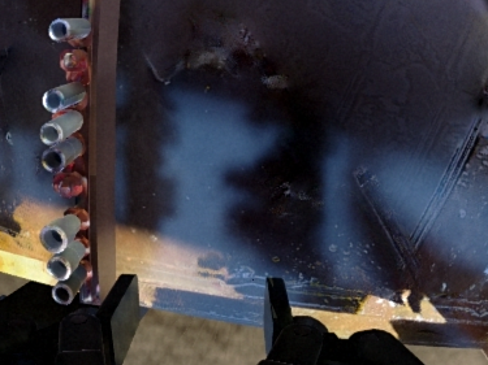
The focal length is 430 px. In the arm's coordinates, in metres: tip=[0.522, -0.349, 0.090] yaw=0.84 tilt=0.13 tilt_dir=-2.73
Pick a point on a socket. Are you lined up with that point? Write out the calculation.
Socket: at (65, 151)
Spot straight below the gripper: (243, 212)
Offset right in the image: about -0.082 m
Offset up in the image: about 0.051 m
Image right, in the arm's axes = (cos(yaw), sin(yaw)) = (cos(0.84), sin(0.84)) = (0.667, 0.745)
Image up, in the arm's axes = (-sin(yaw), cos(yaw)) = (-0.745, 0.667)
Move = offset right * image right + offset up * image up = -0.082 * (0.667, 0.745) + 0.051 * (-0.745, 0.667) = (-0.093, -0.027) m
Goal = tip + move = (0.522, -0.349) + (-0.093, -0.027) = (0.429, -0.376) m
Distance to move = sqrt((-0.093)^2 + (-0.027)^2) = 0.097 m
Lined up (within 0.02 m)? 0.097 >= 0.02, so no
